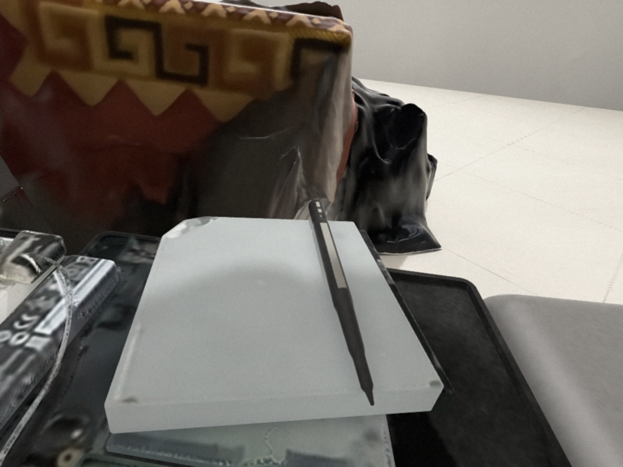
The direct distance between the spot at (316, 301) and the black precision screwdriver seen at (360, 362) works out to 4.2 centimetres.
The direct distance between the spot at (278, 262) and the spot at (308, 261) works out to 1.6 centimetres.
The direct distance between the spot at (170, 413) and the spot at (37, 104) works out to 36.0 centimetres.
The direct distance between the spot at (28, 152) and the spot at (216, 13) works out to 26.0 centimetres.
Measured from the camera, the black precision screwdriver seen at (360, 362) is 14.5 centimetres away.
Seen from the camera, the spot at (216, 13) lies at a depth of 32.9 centimetres.
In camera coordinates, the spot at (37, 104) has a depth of 35.8 centimetres.
